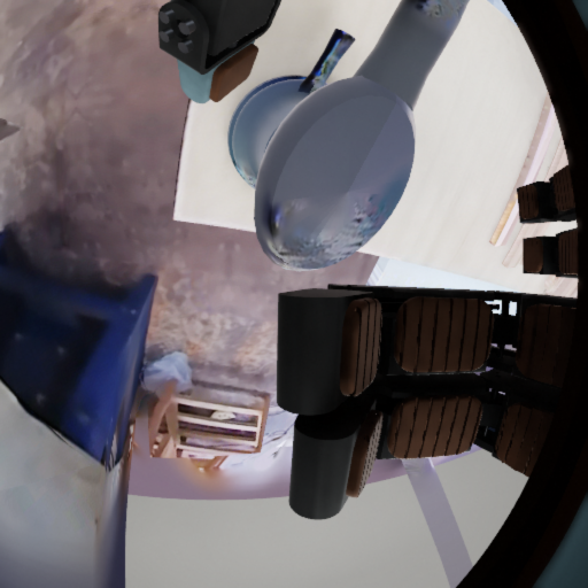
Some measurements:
<question>From the camera, how far is the power sander at (x=296, y=136)?</question>
<answer>About 11.2 centimeters.</answer>
<question>Need depth of the pale wooden strip at (x=547, y=131) from the camera.</question>
<answer>About 23.3 centimeters.</answer>
<question>How long would a straight line from the power sander at (x=296, y=136) to point (x=432, y=146) be?</question>
<answer>About 21.9 centimeters.</answer>
<question>Estimate the depth separation of point (x=201, y=115) relative to point (x=458, y=366).</question>
<answer>About 15.0 centimeters.</answer>
<question>Point (x=458, y=366) from the pale wooden strip at (x=547, y=131), distance?</question>
<answer>About 39.0 centimeters.</answer>
